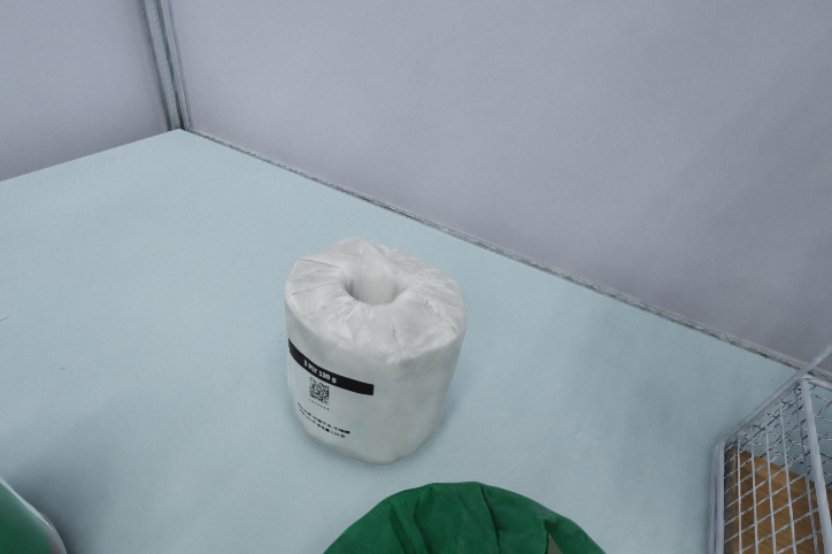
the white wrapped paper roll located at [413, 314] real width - 10 centimetres
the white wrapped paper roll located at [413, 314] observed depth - 24 centimetres
